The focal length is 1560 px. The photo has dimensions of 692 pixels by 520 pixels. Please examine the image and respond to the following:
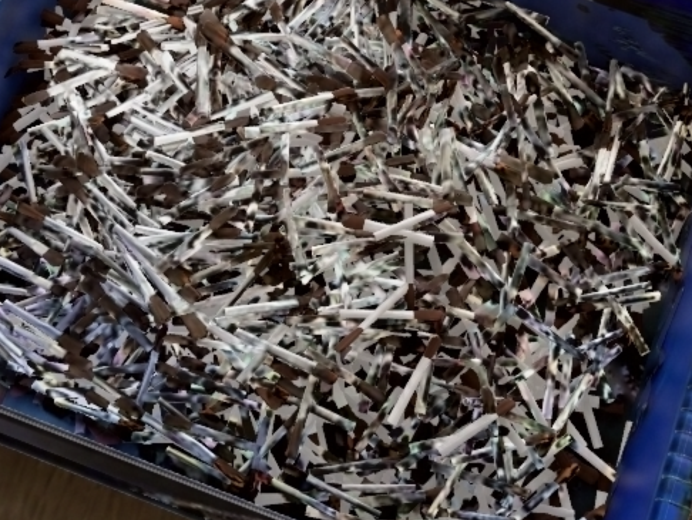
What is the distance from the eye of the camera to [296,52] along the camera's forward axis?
0.611m

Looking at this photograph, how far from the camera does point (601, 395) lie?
62.3 cm

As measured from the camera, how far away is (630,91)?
0.666m

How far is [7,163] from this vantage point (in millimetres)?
630

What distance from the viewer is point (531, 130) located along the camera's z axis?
2.044 ft

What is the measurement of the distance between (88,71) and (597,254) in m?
0.214

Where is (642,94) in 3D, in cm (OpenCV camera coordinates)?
(12.5, -7.0, 67.1)

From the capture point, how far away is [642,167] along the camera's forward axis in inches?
25.49

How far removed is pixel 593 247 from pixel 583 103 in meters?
0.071

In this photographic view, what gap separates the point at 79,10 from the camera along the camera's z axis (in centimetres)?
63.4

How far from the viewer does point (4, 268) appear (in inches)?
24.03

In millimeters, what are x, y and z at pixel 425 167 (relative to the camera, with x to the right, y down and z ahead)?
(30, -35, 597)

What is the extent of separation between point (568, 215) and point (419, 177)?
6.5 centimetres

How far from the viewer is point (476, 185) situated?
0.608 metres

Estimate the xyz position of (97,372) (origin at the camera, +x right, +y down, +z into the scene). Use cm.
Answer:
(-9.4, 4.3, 59.1)
